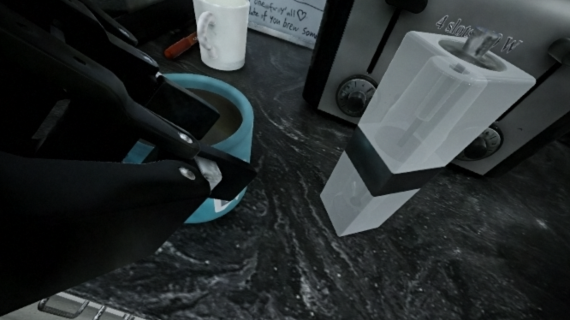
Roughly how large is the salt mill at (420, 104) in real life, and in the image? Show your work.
True span ≈ 14.7 cm
Edge pixels: (320, 197), (474, 55)
Span in the image = √((474 − 320)² + (197 − 55)²) = 209 px
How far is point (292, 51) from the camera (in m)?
0.43
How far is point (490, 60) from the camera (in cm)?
10.4
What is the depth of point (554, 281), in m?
0.22
